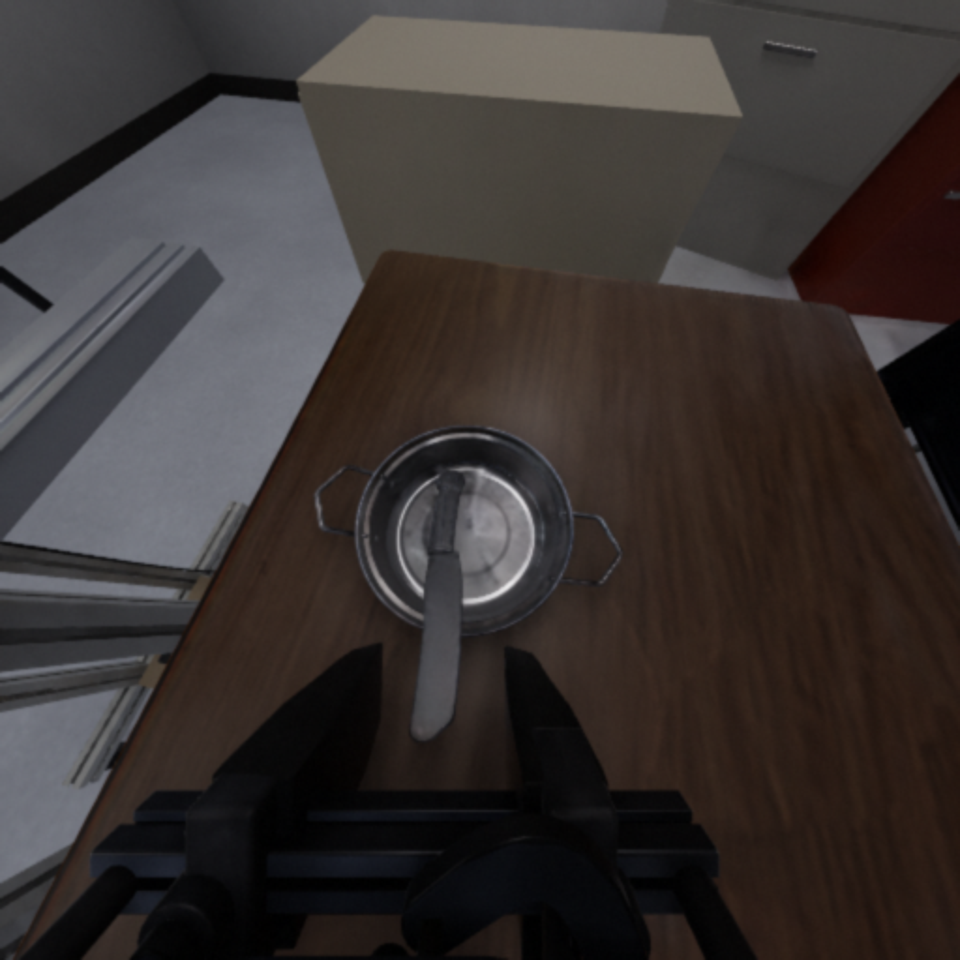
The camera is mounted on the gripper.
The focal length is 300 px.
<question>Gripper fingertips — closer to the grey knife @ (435, 629) or the silver pot @ (503, 524)?</question>
<answer>The grey knife</answer>
<question>What forward distance along the approach axis separates the fingertips from the point at (934, 524) in centimeters?</question>
<answer>Approximately 7.7 centimetres</answer>
<question>Which way is the point at (717, 374), left or right of the gripper jaws?</question>
<answer>Right</answer>
<question>left or right of the jaws: the point at (934, 524)</question>
<answer>Right</answer>
<question>need to line up on the point at (855, 889), how much each way
Measure in centimeters.</question>
<answer>Right: 15.2 centimetres; down: 9.0 centimetres</answer>
<question>How far forward, along the gripper's axis, is the point at (855, 889) from the tips of the jaws in centimeters?</question>
<answer>Approximately 2.1 centimetres</answer>
<question>With 30 centimetres more along my pointing direction, would I still be short of the point at (717, 374)?</question>
<answer>No</answer>
